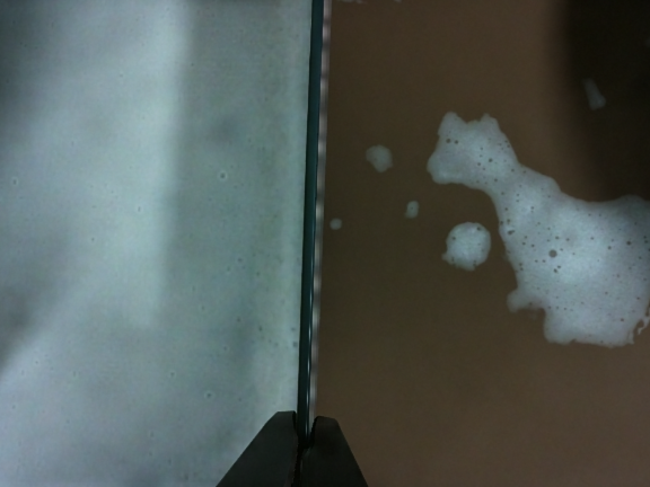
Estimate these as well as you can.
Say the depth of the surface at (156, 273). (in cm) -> 13.3 cm
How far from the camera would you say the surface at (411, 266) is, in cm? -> 18.1 cm
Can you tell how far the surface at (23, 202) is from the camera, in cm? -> 13.9 cm
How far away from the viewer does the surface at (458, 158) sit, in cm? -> 17.8 cm
